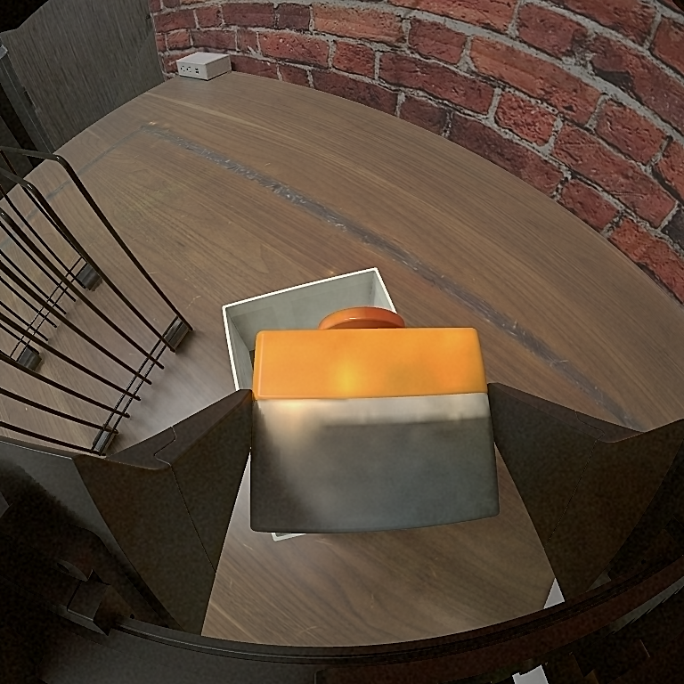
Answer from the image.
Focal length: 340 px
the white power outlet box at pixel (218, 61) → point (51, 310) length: 739 mm.
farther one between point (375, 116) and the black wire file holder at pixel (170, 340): Point (375, 116).
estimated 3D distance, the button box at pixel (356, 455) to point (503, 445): 46 mm.
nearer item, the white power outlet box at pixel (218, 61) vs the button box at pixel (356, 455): The button box.
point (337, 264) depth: 338 mm.
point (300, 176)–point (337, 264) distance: 154 mm.
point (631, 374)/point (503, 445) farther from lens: Point (631, 374).
